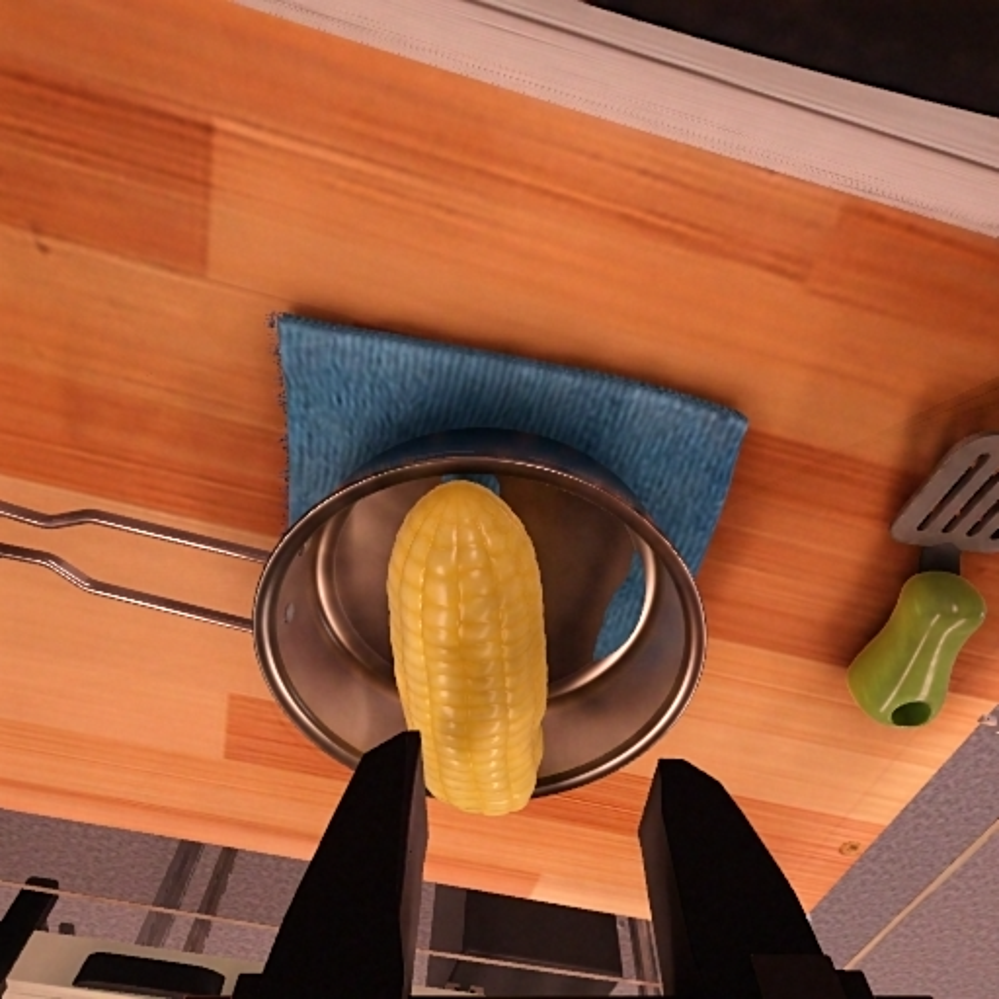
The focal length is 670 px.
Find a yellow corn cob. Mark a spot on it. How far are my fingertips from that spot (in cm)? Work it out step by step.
Where the fingertips would meet: pixel (538, 782), depth ~ 12.6 cm
Yellow corn cob: pixel (459, 551), depth ~ 11.9 cm
Ahead = object depth - fingertip depth = 11.9 - 12.6 = -0.7 cm
Right of the fingertips ~ -1.4 cm
Down from the fingertips ~ -4.4 cm
Straight-line distance = sqrt(ahead**2 + right**2 + down**2) = sqrt((-0.7)**2 + (-1.4)**2 + (-4.4)**2) = 4.7 cm
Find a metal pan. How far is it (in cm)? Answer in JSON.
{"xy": [613, 711], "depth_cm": 17.4}
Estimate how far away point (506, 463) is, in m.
0.12
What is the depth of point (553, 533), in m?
0.16
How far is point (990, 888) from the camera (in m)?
1.16
